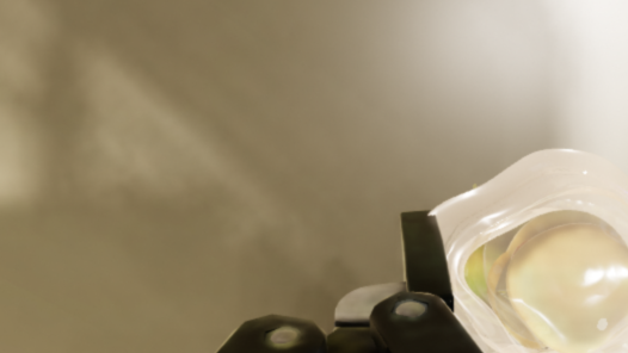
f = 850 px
(1) Let me check the distance from the point at (x=198, y=158) to the point at (x=28, y=86). (Unit: millimeters)
Solution: 48 mm
(2) Let me check the distance from the point at (x=41, y=341) to the point at (x=437, y=166). (Unit: millimeters)
Solution: 121 mm
(3) Let me check the distance from the point at (x=173, y=172) to the point at (x=69, y=2). (Unit: millimeters)
Solution: 51 mm
(4) What distance is the point at (x=173, y=172) from the camera at? (Unit: millimeters)
Solution: 237 mm
(5) camera to the point at (x=28, y=86) distance pls
(Unit: millimeters)
Solution: 233 mm
(6) i need the depth for the point at (x=28, y=31)
(Unit: millimeters)
Solution: 232 mm
(7) distance camera the point at (x=69, y=2)
(Unit: millimeters)
Solution: 232 mm
(8) Find the distance between the point at (x=198, y=158) and the camera. (Unit: millimeters)
Solution: 237 mm
